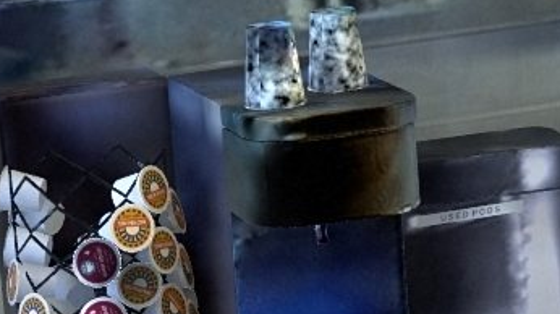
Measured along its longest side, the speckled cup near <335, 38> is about 0.3ft.
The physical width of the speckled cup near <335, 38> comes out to 0.2ft.
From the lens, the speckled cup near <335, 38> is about 11.3ft away.
